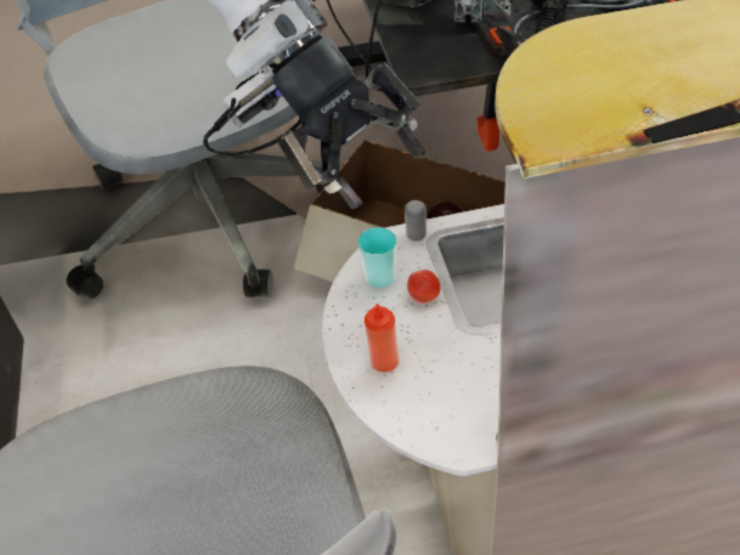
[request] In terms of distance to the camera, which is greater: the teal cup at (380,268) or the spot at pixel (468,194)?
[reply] the spot at pixel (468,194)
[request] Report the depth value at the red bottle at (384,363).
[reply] 1.005 m
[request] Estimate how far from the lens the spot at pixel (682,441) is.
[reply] 0.973 m
